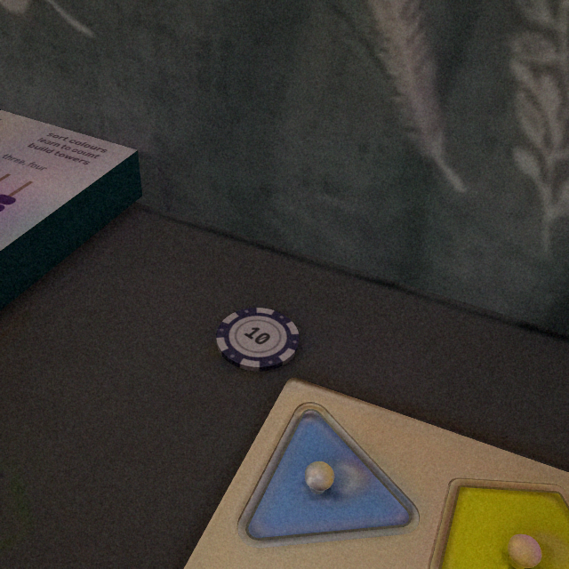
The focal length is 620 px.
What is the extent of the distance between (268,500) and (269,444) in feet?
0.08

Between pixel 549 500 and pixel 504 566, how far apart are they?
0.04m

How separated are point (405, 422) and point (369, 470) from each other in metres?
0.03

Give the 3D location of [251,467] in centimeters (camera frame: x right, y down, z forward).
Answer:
(-1.3, 7.1, 23.9)

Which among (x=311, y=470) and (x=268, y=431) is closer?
(x=311, y=470)

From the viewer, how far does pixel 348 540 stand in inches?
8.62

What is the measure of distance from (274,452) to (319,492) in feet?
0.09

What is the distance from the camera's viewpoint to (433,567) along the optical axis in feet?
0.70

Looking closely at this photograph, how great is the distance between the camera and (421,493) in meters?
0.23

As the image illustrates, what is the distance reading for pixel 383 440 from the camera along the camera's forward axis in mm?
252

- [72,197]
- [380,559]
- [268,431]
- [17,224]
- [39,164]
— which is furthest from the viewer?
[39,164]

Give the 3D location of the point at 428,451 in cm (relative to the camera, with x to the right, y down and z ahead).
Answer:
(5.8, 6.7, 25.0)

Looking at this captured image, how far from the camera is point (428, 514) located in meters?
0.23

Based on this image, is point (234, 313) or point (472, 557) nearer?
point (472, 557)

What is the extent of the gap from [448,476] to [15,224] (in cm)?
23.1

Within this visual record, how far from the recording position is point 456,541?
8.70 inches

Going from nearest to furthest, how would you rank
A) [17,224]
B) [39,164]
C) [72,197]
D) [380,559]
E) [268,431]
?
[380,559] < [268,431] < [17,224] < [72,197] < [39,164]

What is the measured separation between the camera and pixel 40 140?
369mm

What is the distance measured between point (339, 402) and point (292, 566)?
0.07 meters

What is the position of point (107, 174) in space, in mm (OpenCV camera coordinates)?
(-100, -62, 347)

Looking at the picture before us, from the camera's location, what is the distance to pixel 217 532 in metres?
0.22

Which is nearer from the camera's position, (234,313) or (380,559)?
(380,559)

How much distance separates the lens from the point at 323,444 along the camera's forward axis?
249 mm
